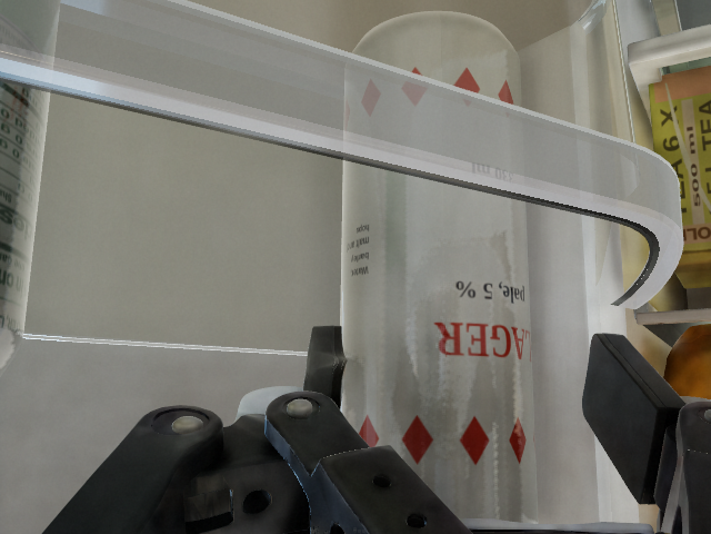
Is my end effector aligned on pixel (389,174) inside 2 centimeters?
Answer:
No.
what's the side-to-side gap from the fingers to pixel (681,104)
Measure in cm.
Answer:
Right: 21.5 centimeters.
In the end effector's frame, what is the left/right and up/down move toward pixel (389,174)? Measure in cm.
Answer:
Left: 1.5 centimeters / up: 4.0 centimeters.
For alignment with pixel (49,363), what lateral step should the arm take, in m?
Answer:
Left: 0.113 meters.
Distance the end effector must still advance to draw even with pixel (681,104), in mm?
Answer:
355 millimeters.
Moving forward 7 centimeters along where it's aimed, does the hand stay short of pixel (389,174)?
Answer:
No.
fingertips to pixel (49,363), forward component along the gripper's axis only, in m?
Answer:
0.029 meters.
